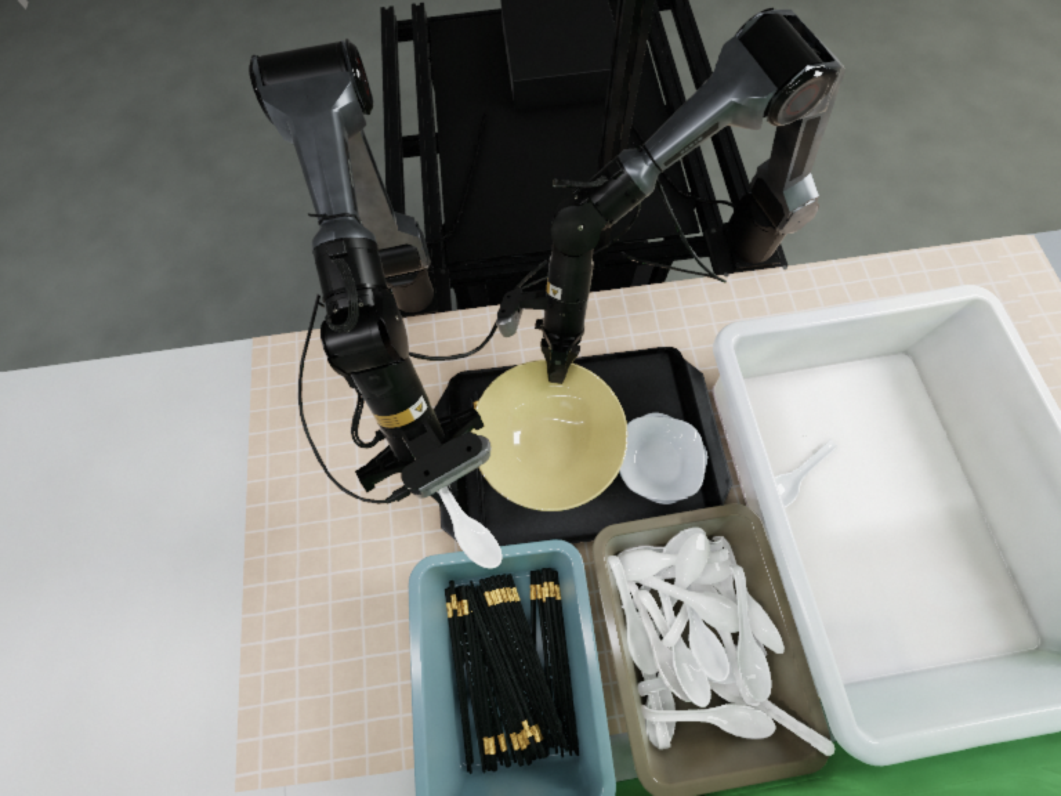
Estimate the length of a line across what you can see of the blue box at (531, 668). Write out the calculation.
Actual size ≈ 22.9 cm
Opposite edges: (410, 674), (599, 666)
Size in the image = √((599 − 410)² + (674 − 666)²) = 189 px
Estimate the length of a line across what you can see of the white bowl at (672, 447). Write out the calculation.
Actual size ≈ 12.4 cm
Opposite edges: (662, 417), (662, 499)
Size in the image = 499 − 417 = 82 px
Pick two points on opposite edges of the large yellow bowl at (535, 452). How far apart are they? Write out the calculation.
Actual size ≈ 21.9 cm
Opposite edges: (534, 361), (567, 509)
Size in the image = √((567 − 534)² + (509 − 361)²) = 152 px
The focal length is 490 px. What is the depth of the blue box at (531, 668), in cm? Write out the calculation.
Distance from the camera = focal length × actual size ÷ size in the image = 490 × 22.9 ÷ 189 = 59.4 cm
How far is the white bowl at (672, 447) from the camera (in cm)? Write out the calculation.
Distance from the camera = focal length × actual size ÷ size in the image = 490 × 12.4 ÷ 82 = 74.1 cm
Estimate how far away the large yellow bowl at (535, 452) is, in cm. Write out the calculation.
Distance from the camera = focal length × actual size ÷ size in the image = 490 × 21.9 ÷ 152 = 70.6 cm
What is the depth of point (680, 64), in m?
2.054
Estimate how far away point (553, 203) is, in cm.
97.8
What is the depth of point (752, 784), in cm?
55.1
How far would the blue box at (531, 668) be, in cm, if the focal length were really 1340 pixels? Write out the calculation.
Distance from the camera = focal length × actual size ÷ size in the image = 1340 × 22.9 ÷ 189 = 162.4 cm
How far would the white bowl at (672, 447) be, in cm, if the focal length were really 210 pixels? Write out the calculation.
Distance from the camera = focal length × actual size ÷ size in the image = 210 × 12.4 ÷ 82 = 31.8 cm
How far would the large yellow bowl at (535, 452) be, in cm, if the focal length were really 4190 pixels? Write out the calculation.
Distance from the camera = focal length × actual size ÷ size in the image = 4190 × 21.9 ÷ 152 = 603.7 cm
